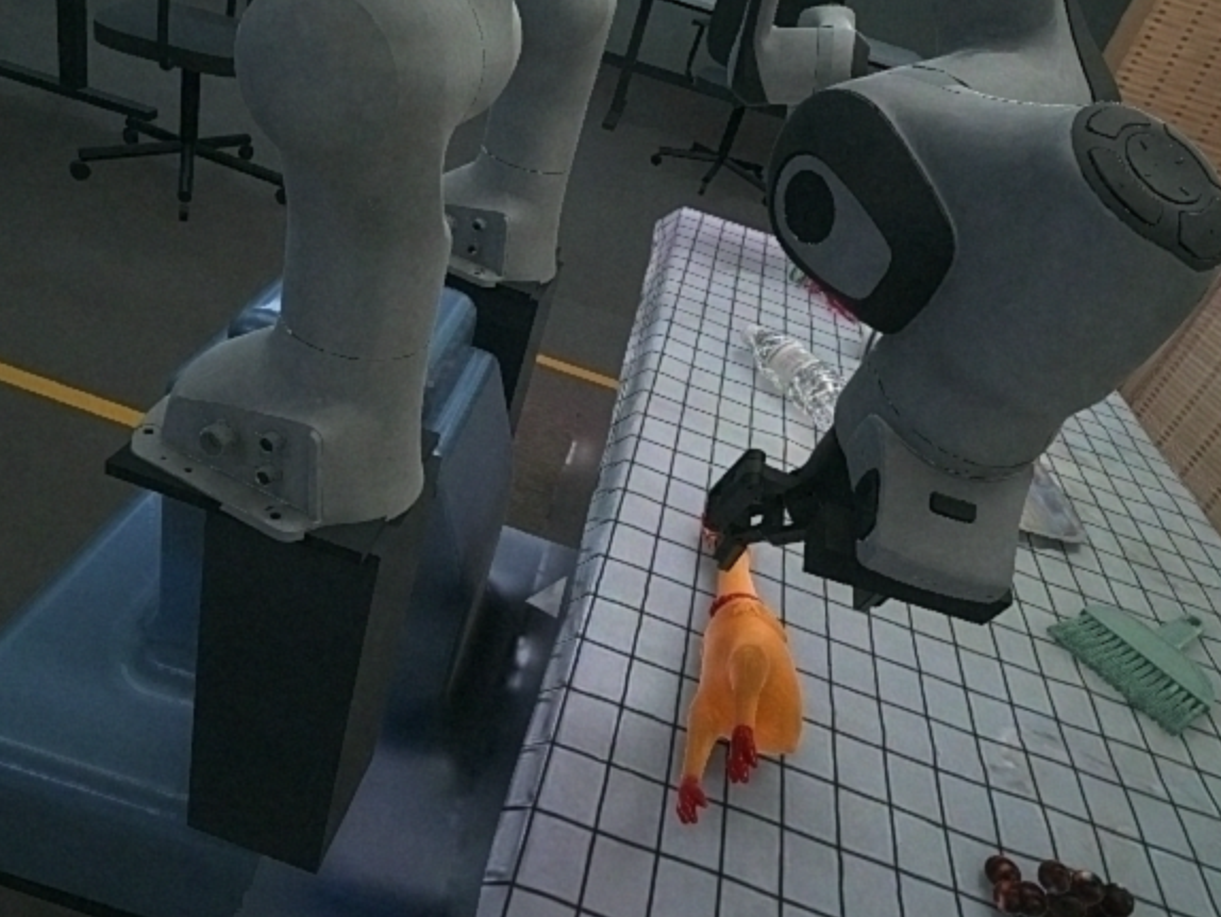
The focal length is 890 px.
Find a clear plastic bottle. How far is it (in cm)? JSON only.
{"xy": [790, 358], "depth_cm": 101.9}
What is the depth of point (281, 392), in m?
0.626
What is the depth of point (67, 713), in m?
0.959
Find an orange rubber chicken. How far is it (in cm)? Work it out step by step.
Pixel: (762, 677)
Edge pixels: (700, 682), (801, 697)
Size in pixels = sqrt((801 - 700)^2 + (697 - 682)^2) = 102 px
Real size: about 6.5 cm
Distance from the camera = focal length * real size / size in pixels = 890 * 6.5 / 102 = 56.7 cm
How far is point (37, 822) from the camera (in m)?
0.913
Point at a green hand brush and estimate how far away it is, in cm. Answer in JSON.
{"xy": [1134, 641], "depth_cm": 80.2}
